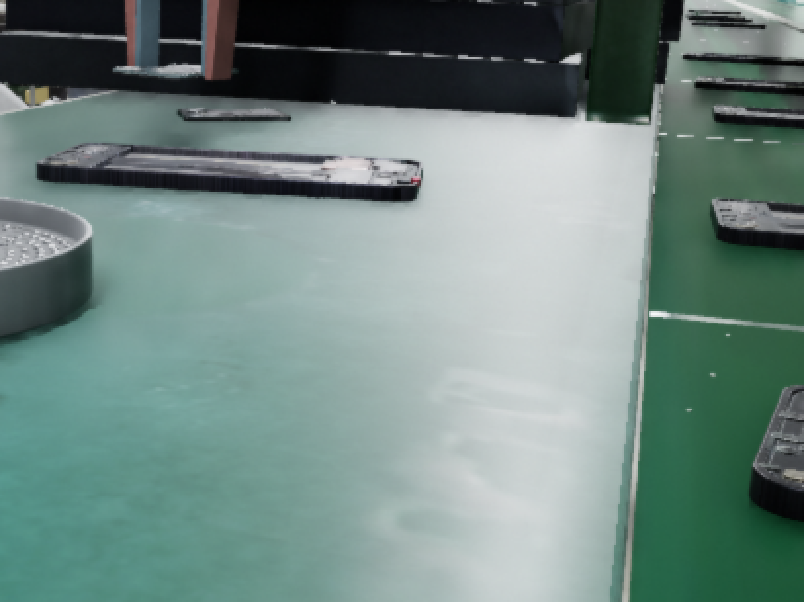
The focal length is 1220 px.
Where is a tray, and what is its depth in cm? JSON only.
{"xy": [310, 81], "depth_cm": 88.2}
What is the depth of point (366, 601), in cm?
19.3
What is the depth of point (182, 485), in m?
0.233
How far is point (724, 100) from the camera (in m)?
1.153
